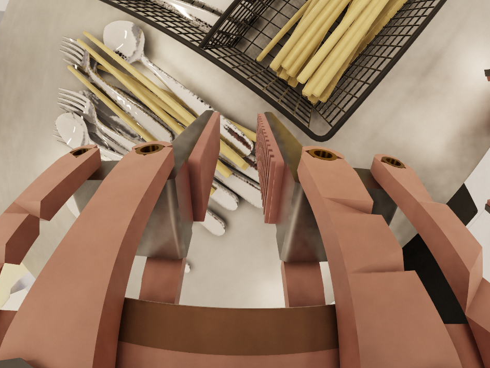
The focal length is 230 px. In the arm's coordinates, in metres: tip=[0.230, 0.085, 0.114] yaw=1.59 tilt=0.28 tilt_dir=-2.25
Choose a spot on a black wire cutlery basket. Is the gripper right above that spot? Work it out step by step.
Black wire cutlery basket: pixel (302, 127)
Spot straight below the gripper: (260, 122)
Offset right in the image ≈ 0.030 m
Offset up in the image ≈ 0.003 m
Image right, in the arm's axes = (cos(yaw), sin(yaw)) = (cos(1.59), sin(1.59)) = (-0.019, 1.000)
Image up, in the arm's axes = (-sin(yaw), cos(yaw)) = (-1.000, -0.019)
Move = offset right × image right + offset up × image up = 0.030 × (-0.019, 1.000) + 0.003 × (-1.000, -0.019) = (-0.004, 0.030) m
New position = tip + move = (0.230, 0.085) + (-0.004, 0.030) = (0.226, 0.115) m
Length of the move = √((-0.004)² + 0.030²) = 0.030 m
Lined up (within 0.02 m)? 0.030 ≥ 0.02, so no
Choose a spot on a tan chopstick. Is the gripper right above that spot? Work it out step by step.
Tan chopstick: pixel (148, 137)
Spot straight below the gripper: (260, 122)
Offset right in the image ≈ -0.095 m
Offset up in the image ≈ -0.013 m
Image right, in the arm's axes = (cos(yaw), sin(yaw)) = (cos(1.59), sin(1.59)) = (-0.019, 1.000)
Image up, in the arm's axes = (-sin(yaw), cos(yaw)) = (-1.000, -0.019)
Move = offset right × image right + offset up × image up = -0.095 × (-0.019, 1.000) + (-0.013) × (-1.000, -0.019) = (0.015, -0.095) m
New position = tip + move = (0.230, 0.085) + (0.015, -0.095) = (0.245, -0.010) m
Length of the move = √(0.015² + (-0.095)²) = 0.096 m
Lined up (within 0.02 m)? 0.096 ≥ 0.02, so no
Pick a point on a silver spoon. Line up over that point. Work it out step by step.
Silver spoon: pixel (126, 46)
Spot straight below the gripper: (260, 122)
Offset right in the image ≈ -0.130 m
Offset up in the image ≈ 0.078 m
Image right, in the arm's axes = (cos(yaw), sin(yaw)) = (cos(1.59), sin(1.59)) = (-0.019, 1.000)
Image up, in the arm's axes = (-sin(yaw), cos(yaw)) = (-1.000, -0.019)
Move = offset right × image right + offset up × image up = -0.130 × (-0.019, 1.000) + 0.078 × (-1.000, -0.019) = (-0.076, -0.131) m
New position = tip + move = (0.230, 0.085) + (-0.076, -0.131) = (0.154, -0.046) m
Length of the move = √((-0.076)² + (-0.131)²) = 0.151 m
Lined up already (within 0.02 m)? 0.151 ≥ 0.02, so no
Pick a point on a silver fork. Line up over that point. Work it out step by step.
Silver fork: pixel (90, 117)
Spot straight below the gripper: (260, 122)
Offset right in the image ≈ -0.171 m
Offset up in the image ≈ 0.009 m
Image right, in the arm's axes = (cos(yaw), sin(yaw)) = (cos(1.59), sin(1.59)) = (-0.019, 1.000)
Image up, in the arm's axes = (-sin(yaw), cos(yaw)) = (-1.000, -0.019)
Move = offset right × image right + offset up × image up = -0.171 × (-0.019, 1.000) + 0.009 × (-1.000, -0.019) = (-0.006, -0.171) m
New position = tip + move = (0.230, 0.085) + (-0.006, -0.171) = (0.224, -0.086) m
Length of the move = √((-0.006)² + (-0.171)²) = 0.171 m
Lined up already (within 0.02 m)? 0.171 ≥ 0.02, so no
